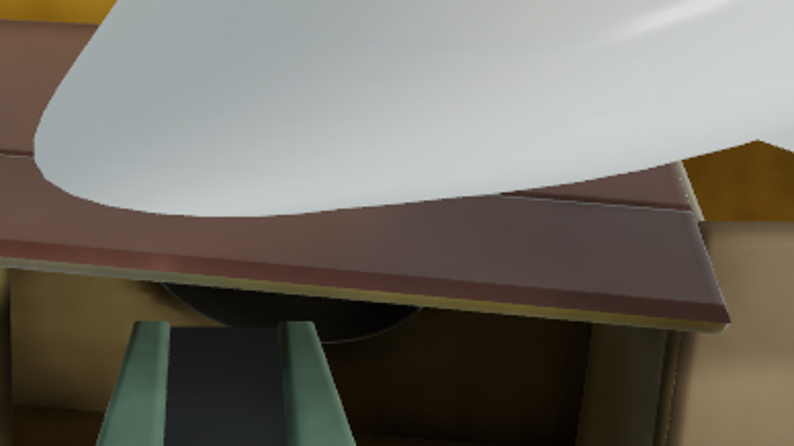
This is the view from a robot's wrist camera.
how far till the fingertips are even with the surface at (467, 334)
Around 3.9 inches.
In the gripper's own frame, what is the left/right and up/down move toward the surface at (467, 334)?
Right by 2.0 inches and down by 1.6 inches.
